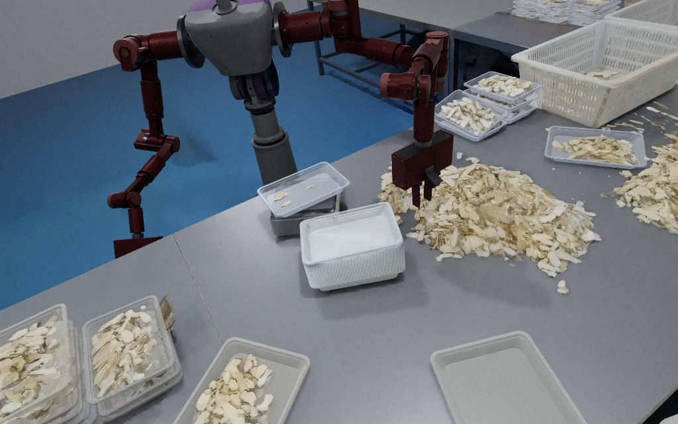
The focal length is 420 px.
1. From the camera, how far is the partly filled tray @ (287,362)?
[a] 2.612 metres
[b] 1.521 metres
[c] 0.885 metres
c
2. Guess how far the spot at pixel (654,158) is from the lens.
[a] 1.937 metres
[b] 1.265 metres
b
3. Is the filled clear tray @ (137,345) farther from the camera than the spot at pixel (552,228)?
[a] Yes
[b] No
b
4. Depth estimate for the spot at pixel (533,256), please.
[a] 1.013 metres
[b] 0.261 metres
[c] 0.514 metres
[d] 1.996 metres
a
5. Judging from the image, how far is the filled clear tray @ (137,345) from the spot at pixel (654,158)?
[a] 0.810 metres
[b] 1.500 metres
b
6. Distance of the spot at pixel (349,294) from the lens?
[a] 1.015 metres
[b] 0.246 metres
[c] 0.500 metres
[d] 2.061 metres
a
